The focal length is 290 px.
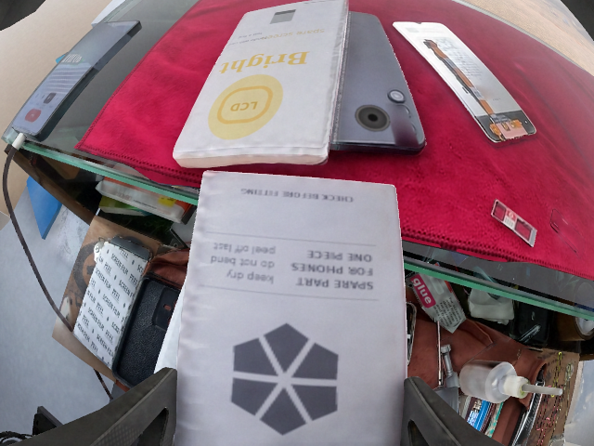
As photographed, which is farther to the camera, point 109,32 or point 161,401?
point 109,32

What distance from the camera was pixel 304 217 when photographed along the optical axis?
0.110 meters

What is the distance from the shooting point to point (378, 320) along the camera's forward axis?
0.094 meters

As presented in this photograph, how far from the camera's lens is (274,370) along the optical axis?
88 millimetres

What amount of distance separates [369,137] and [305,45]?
85mm

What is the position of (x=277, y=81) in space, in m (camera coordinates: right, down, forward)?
(-0.013, -0.091, 0.171)

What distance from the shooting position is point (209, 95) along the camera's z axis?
0.174 m

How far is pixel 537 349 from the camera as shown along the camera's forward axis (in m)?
0.306

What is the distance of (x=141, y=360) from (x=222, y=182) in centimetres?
32.5

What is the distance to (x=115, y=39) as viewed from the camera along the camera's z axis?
8.93 inches

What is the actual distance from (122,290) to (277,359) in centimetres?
33.7

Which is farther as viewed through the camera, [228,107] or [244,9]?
[244,9]

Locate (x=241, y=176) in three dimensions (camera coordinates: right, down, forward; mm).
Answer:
(-23, -19, 117)

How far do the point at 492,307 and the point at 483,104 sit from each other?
28.2 centimetres

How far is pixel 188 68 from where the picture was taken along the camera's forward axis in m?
0.211

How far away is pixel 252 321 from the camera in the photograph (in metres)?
0.095
